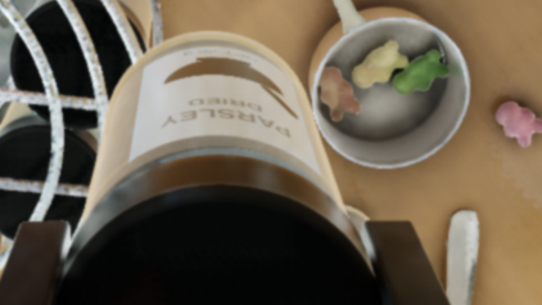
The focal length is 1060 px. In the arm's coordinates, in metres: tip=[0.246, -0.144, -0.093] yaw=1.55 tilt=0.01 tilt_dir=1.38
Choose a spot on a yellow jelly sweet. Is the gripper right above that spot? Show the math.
Yellow jelly sweet: at (383, 70)
Spot straight below the gripper: (213, 258)
Gap right in the picture: about 0.081 m
Gap up in the picture: about -0.048 m, after correcting for the viewing angle (in raw pixels, the point is above the landing spot)
Picture right, in the arm's axes = (cos(yaw), sin(yaw)) = (cos(1.55), sin(1.55)) = (0.021, 1.000)
Picture up, in the arm's axes = (-sin(yaw), cos(yaw)) = (-1.000, 0.021)
Move = gap right * picture right + gap up * picture up = 0.081 * (0.021, 1.000) + (-0.048) * (-1.000, 0.021) = (0.050, 0.080) m
Target = tip + move = (0.246, -0.144) + (0.050, 0.080) = (0.296, -0.064) m
Length of the move = sqrt(0.050^2 + 0.080^2) = 0.094 m
Lined up (within 0.02 m)? 0.094 >= 0.02, so no
